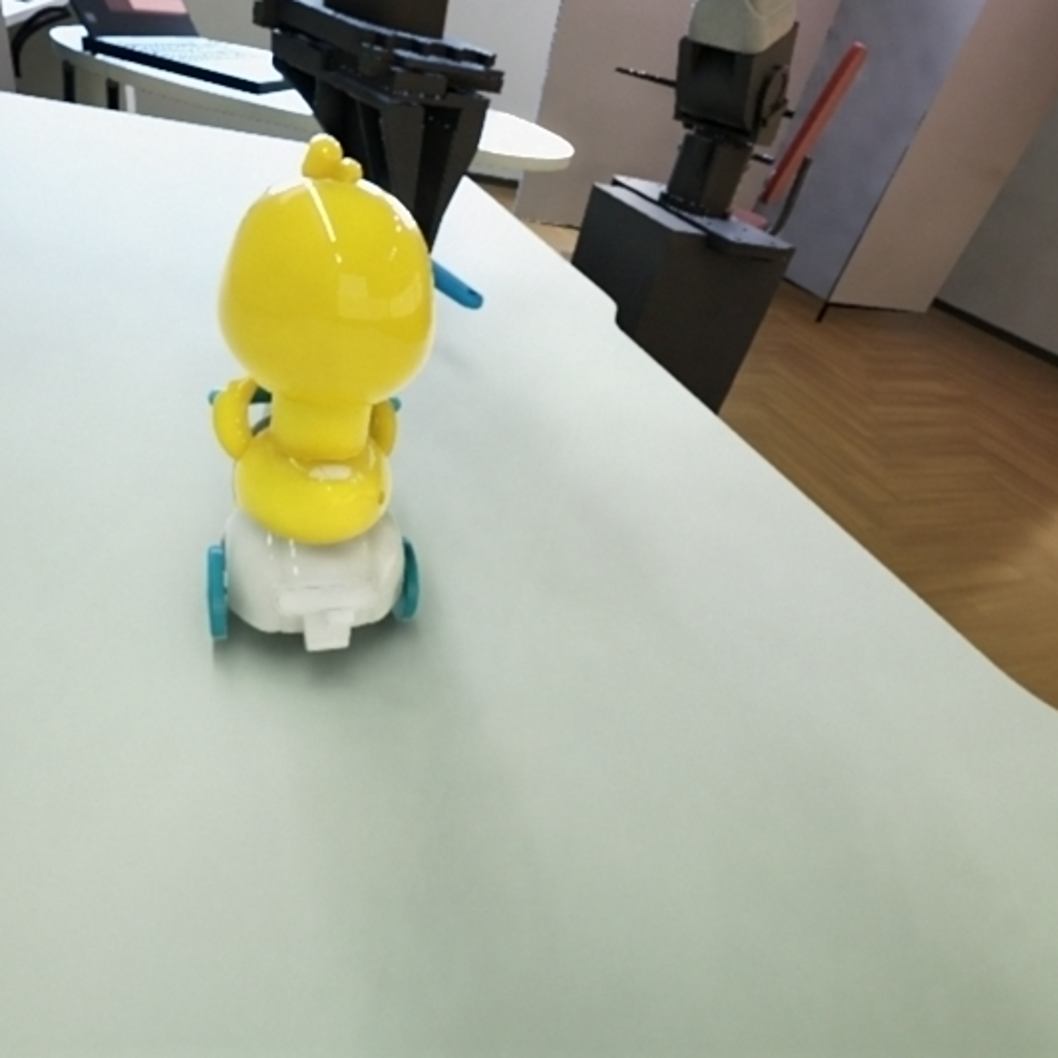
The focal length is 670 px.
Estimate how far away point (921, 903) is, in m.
0.17
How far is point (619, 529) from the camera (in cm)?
26.7
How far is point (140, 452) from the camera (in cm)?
24.1
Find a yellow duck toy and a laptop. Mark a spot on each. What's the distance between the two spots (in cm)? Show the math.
Yellow duck toy: at (283, 297), depth ~ 13.7 cm
Laptop: at (162, 34), depth ~ 121.5 cm
Gap across the image ~ 95.6 cm
Depth gap = 121.5 - 13.7 = 107.8 cm
Distance = sqrt(gap across the image**2 + depth gap**2) = sqrt(95.6**2 + 107.8**2) = 144.1 cm
